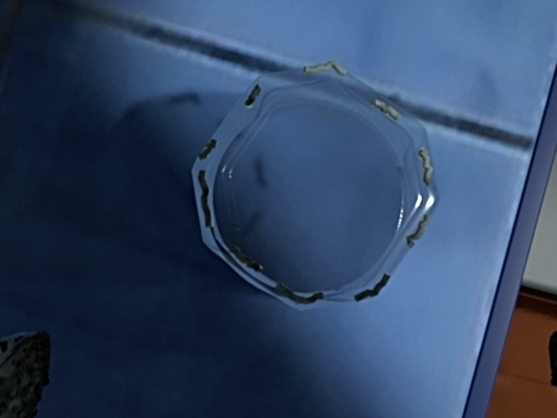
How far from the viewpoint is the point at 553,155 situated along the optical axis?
254mm

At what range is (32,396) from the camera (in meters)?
0.126

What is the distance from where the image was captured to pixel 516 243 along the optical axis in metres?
0.253

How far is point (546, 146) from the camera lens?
0.254 metres

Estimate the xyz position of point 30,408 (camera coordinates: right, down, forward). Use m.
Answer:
(-0.044, 0.036, 0.126)

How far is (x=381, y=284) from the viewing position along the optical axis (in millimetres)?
184

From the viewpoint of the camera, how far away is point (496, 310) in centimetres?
25.2

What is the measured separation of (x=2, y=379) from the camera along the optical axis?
0.116m

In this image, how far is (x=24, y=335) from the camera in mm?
126

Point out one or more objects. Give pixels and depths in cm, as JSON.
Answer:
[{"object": "clear glass", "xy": [312, 157], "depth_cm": 18.8}]

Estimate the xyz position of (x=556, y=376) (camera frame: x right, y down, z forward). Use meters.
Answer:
(0.051, 0.031, 0.131)
